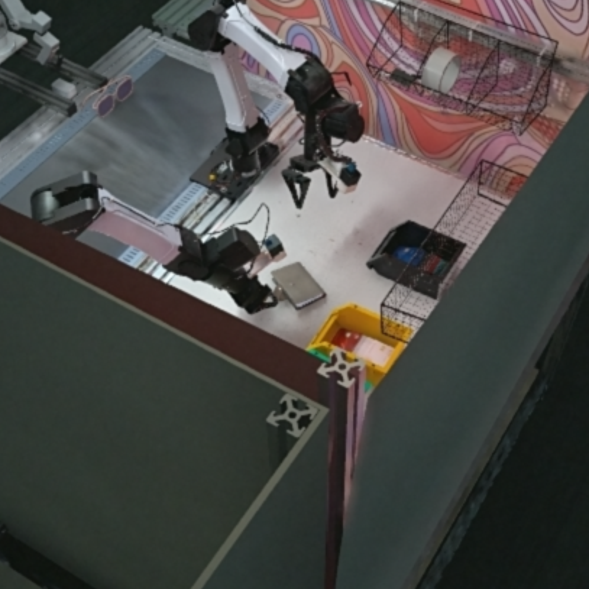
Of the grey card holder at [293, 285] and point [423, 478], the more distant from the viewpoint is the grey card holder at [293, 285].
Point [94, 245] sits 2.09 metres from the camera.
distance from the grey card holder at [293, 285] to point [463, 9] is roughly 0.66 metres
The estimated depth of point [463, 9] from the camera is 1.91 metres.
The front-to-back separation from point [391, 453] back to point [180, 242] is 0.79 metres.
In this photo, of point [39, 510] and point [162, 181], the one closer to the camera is point [39, 510].
